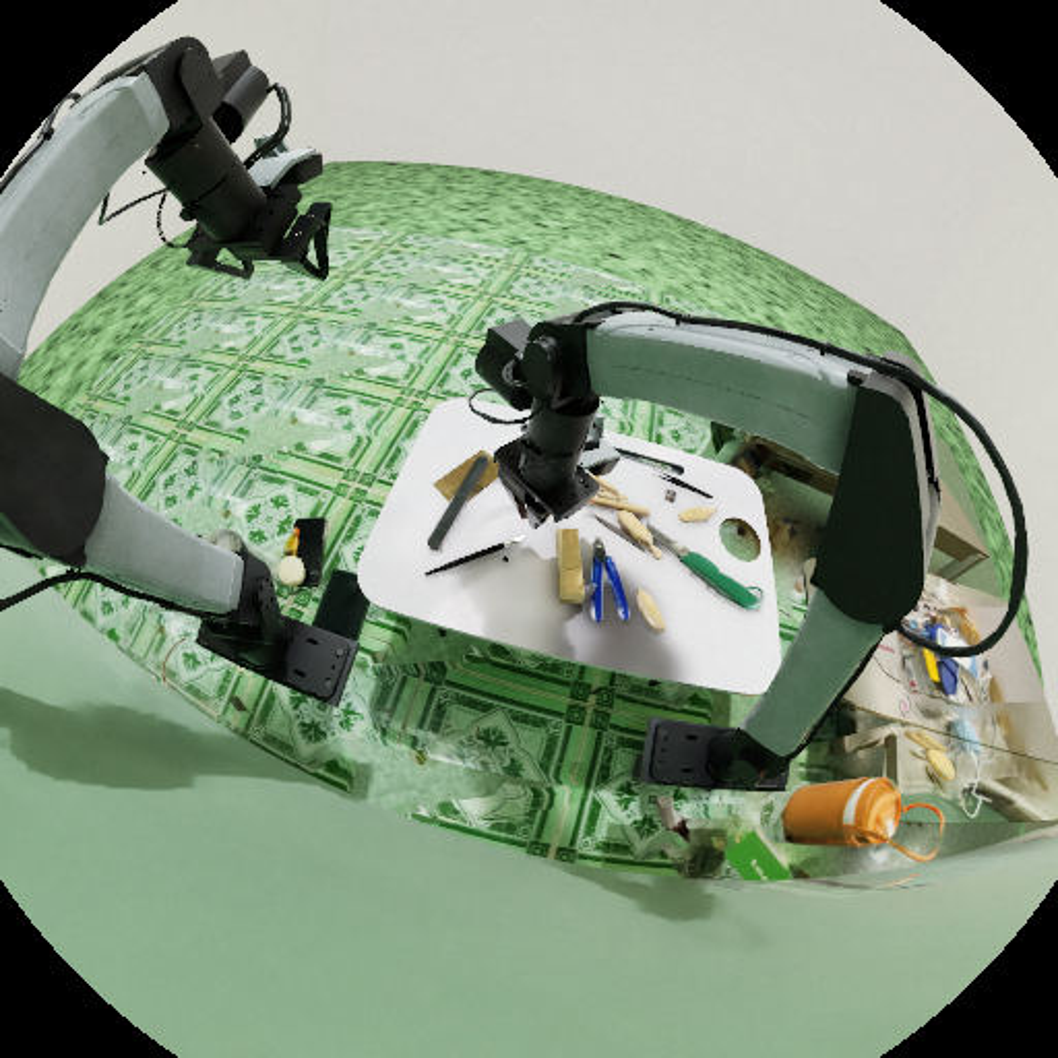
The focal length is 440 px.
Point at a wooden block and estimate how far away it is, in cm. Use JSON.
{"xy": [577, 594], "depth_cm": 51.3}
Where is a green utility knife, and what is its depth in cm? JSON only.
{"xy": [691, 561], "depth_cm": 57.3}
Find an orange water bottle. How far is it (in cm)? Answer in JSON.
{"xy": [804, 815], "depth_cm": 50.8}
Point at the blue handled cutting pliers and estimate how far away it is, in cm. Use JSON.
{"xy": [610, 561], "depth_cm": 56.1}
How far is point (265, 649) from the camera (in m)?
0.39
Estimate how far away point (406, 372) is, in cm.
108.1
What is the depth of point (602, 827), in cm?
59.8
